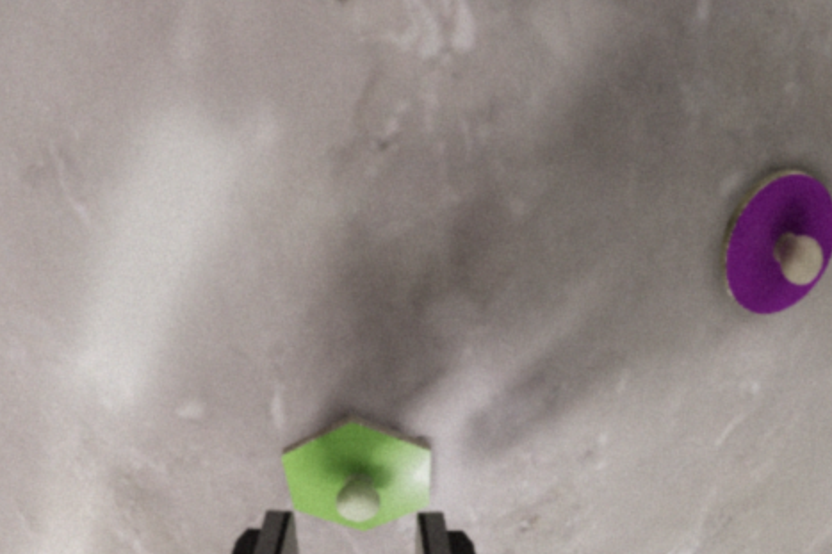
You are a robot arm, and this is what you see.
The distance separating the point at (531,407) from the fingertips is 63 millimetres.
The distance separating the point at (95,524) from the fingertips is 115 millimetres.
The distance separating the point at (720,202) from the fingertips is 131 millimetres.
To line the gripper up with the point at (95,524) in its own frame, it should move 105 millimetres left and 31 millimetres down.
